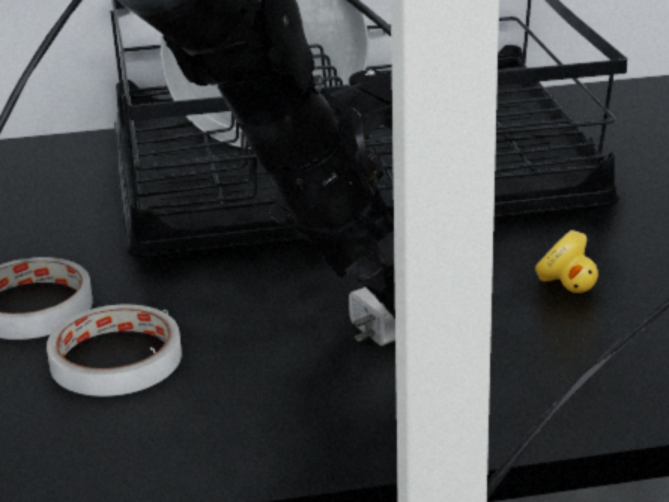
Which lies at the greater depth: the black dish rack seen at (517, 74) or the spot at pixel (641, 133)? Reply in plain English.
The spot at pixel (641, 133), it's more distant.

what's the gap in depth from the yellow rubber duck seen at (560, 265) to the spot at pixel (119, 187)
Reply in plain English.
Something like 197 mm.

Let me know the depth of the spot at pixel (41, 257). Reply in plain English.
About 1081 mm from the camera.

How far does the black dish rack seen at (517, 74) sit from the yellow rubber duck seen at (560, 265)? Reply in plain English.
Around 168 mm, point to point.

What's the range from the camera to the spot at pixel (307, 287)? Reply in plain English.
Maybe 1064 mm.

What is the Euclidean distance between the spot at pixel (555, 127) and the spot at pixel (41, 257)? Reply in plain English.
Around 424 mm, point to point.

